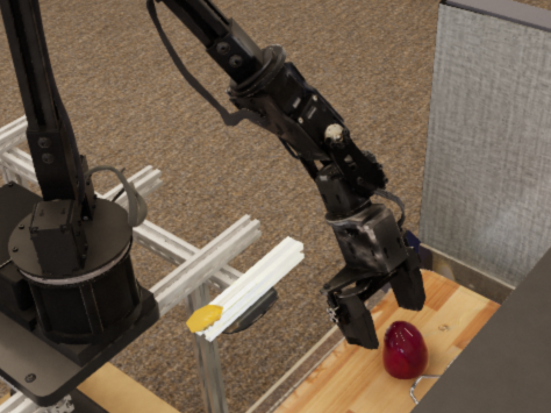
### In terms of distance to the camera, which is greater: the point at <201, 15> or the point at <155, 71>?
The point at <155, 71>.

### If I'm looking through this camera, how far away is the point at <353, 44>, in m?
2.22 m.

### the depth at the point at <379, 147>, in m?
1.87 m.

